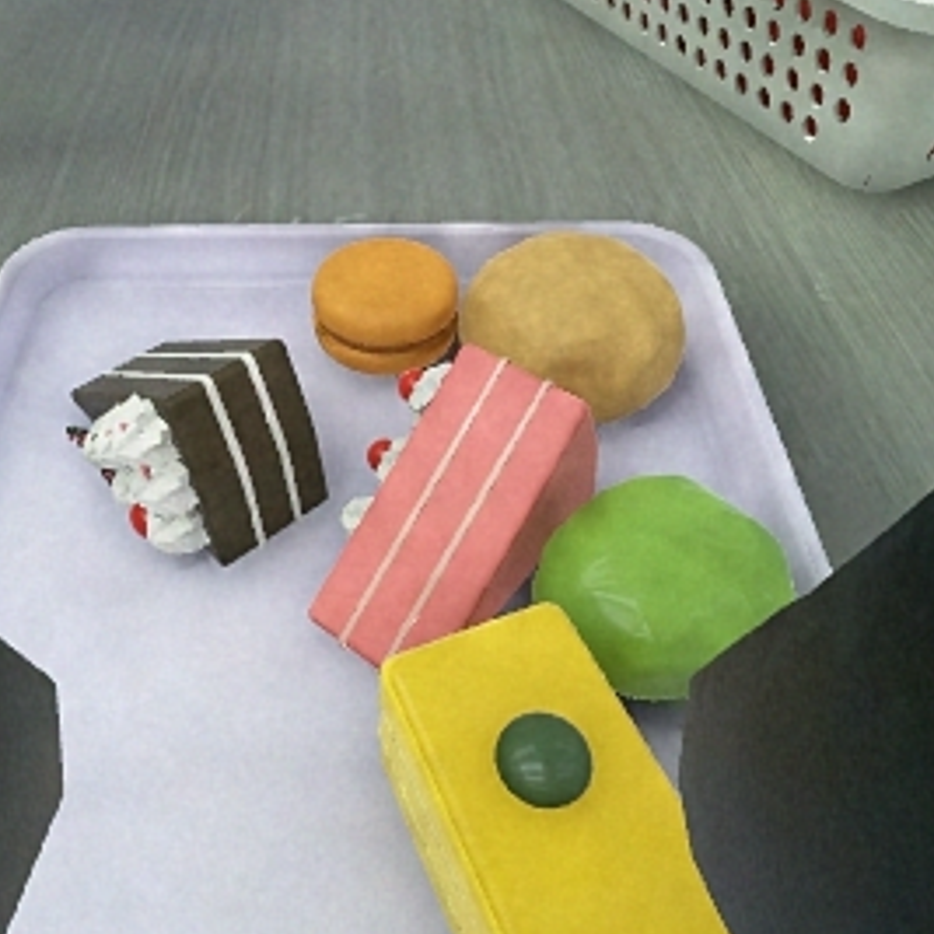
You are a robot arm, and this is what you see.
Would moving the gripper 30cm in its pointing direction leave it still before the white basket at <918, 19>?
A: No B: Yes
A
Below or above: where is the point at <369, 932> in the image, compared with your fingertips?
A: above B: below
B
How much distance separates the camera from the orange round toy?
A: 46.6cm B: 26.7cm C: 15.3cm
B
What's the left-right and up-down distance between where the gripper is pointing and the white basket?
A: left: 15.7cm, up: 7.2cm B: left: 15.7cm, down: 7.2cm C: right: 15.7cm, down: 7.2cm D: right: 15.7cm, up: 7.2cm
D
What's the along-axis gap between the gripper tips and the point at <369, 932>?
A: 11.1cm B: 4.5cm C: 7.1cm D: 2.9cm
C
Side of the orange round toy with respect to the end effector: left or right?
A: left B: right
B
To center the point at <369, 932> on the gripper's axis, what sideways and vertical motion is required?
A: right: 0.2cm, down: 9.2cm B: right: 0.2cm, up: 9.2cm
A
